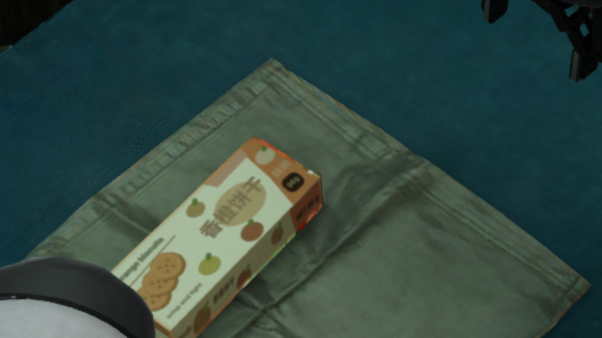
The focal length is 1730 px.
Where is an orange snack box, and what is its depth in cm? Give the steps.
Pixel: (239, 200)
Edge pixels: (182, 202), (255, 275)
Size in pixels = √((255 − 182)² + (275 − 202)²) = 103 px
Physical size ≈ 9.9 cm
Depth = focal length × physical size / size in pixels = 1730 × 9.9 / 103 = 166.3 cm
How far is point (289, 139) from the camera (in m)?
1.768
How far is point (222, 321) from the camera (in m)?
1.638
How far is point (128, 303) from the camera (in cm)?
90.5
